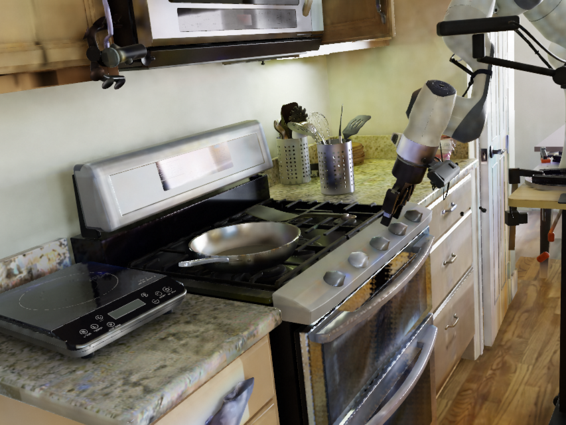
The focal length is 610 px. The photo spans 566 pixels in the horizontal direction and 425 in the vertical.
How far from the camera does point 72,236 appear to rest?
1.600 metres

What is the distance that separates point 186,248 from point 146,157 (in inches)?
11.14

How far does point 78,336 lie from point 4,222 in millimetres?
508

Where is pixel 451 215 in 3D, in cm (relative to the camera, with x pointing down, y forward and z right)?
(1.1, 225.4, 62.2)

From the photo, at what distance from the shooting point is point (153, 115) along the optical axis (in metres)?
1.828

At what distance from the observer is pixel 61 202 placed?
156.5 centimetres

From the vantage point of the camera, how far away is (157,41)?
1255mm

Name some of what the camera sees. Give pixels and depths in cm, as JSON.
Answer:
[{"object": "silver frying pan", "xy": [262, 247], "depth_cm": 152.0}, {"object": "dark flat slab", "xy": [57, 323], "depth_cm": 110.2}, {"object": "stovetop", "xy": [320, 249], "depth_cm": 150.1}, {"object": "silver perforated utensil holder", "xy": [329, 155], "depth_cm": 205.7}]

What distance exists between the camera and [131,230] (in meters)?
1.568

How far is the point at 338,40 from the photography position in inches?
71.64

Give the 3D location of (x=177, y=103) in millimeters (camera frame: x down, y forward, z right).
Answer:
(-342, 1913, -333)

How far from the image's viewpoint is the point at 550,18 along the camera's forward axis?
1.612 meters

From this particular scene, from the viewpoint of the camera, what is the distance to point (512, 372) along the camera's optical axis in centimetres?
259.6

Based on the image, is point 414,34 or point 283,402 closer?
point 283,402

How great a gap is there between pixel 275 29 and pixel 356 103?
1119 mm

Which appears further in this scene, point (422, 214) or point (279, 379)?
point (422, 214)

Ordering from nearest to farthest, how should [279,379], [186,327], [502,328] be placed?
[186,327] < [279,379] < [502,328]

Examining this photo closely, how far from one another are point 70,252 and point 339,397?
2.587 feet
